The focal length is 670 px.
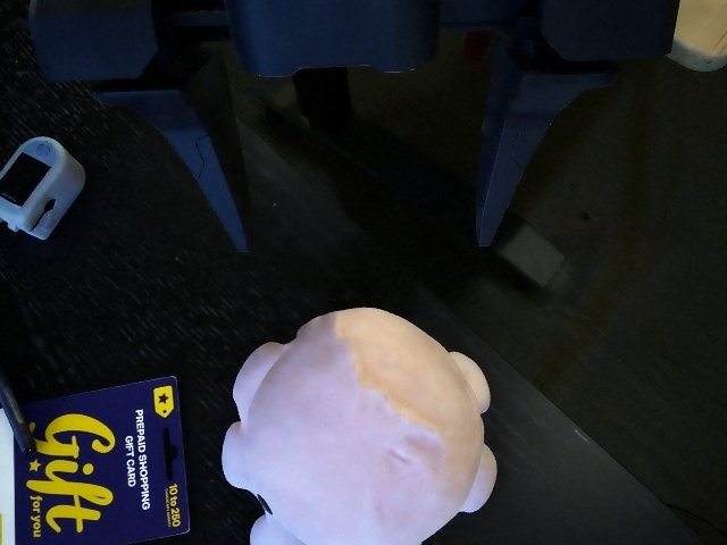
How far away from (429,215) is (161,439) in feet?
2.875

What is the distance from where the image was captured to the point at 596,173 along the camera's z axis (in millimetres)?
1226

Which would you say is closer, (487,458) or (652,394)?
(487,458)

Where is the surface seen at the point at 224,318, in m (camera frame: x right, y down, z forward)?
(-0.088, 0.029, 0.427)

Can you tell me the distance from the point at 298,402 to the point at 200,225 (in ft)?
0.653

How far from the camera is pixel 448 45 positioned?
1.328m

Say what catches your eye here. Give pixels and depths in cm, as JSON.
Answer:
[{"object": "stuffed octopus", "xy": [361, 413], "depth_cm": 28.4}, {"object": "dark pen", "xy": [14, 416], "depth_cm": 40.5}]

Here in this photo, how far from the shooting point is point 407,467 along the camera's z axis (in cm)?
28.5

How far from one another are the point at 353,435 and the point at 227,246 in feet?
0.655

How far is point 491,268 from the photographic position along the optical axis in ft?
3.880

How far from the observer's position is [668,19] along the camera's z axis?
187mm

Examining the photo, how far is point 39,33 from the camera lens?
0.633 ft

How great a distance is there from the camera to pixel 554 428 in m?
0.394

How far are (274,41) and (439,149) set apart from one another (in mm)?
1140

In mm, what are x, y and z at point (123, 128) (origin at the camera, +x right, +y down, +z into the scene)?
(-169, -101, 474)

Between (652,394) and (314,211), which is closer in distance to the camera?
(314,211)

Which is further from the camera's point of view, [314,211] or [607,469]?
[314,211]

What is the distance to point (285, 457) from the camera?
28.6cm
